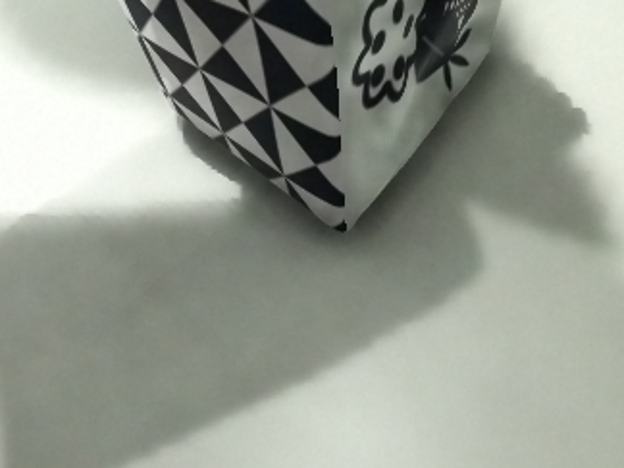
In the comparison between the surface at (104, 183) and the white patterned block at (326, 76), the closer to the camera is the white patterned block at (326, 76).
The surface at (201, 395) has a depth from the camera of 0.17 m.
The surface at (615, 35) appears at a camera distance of 0.21 m.
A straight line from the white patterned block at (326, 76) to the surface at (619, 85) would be 0.11 m long.
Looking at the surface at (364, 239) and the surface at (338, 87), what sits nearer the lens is the surface at (338, 87).
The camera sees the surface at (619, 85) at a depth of 0.20 m.
